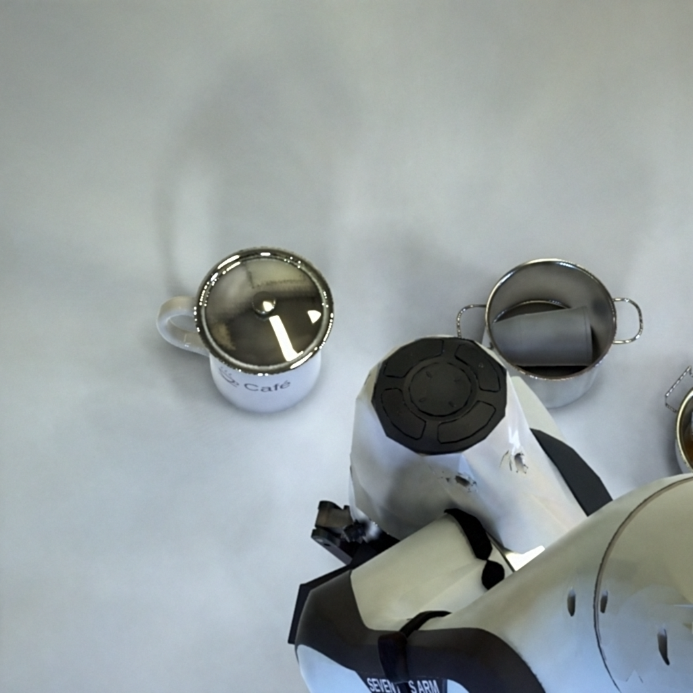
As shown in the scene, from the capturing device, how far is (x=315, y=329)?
4.807 ft

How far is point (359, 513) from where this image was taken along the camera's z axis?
47.08 inches

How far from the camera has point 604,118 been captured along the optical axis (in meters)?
1.644

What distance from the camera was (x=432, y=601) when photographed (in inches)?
41.77

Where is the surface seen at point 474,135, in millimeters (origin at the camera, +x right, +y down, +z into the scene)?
(99, -164, 1636)

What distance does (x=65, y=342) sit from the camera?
1.565 m

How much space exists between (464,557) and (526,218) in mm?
581

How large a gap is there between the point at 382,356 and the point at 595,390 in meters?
0.159

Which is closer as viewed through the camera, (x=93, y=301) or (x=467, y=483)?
(x=467, y=483)

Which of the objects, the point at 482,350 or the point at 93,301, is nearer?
the point at 482,350

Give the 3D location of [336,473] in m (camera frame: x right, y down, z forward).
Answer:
(-0.008, 0.092, 1.530)

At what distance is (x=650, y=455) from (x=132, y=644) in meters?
0.399

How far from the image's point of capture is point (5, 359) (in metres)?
1.559

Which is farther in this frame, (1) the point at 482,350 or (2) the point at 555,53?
(2) the point at 555,53

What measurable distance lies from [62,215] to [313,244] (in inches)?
7.57

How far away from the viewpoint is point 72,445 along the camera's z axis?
1.534 meters

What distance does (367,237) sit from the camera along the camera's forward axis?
1.602 m
